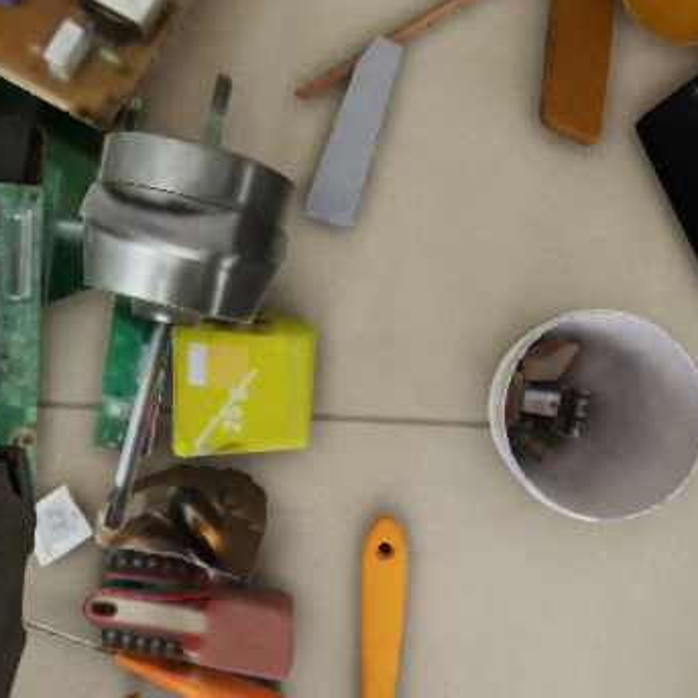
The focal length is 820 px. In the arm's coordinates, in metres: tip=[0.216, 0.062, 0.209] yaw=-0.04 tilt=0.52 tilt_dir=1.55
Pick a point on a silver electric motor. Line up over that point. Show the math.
Silver electric motor: at (196, 210)
Going straight down, the gripper lands at: (400, 388)
Offset right in the picture ≈ -0.075 m
Offset up in the picture ≈ 0.066 m
Picture right, in the arm's axes = (cos(yaw), sin(yaw)) = (cos(-0.04), sin(-0.04)) = (0.999, -0.040)
Picture up, in the arm's axes = (-sin(yaw), cos(yaw)) = (0.040, 0.999)
Move = offset right × picture right + offset up × picture up = -0.075 × (0.999, -0.040) + 0.066 × (0.040, 0.999) = (-0.072, 0.069) m
Target = tip + move = (0.216, 0.062) + (-0.072, 0.069) = (0.144, 0.131) m
Distance to move = √((-0.072)² + 0.069²) = 0.100 m
Lined up already (within 0.02 m)? 0.100 ≥ 0.02, so no
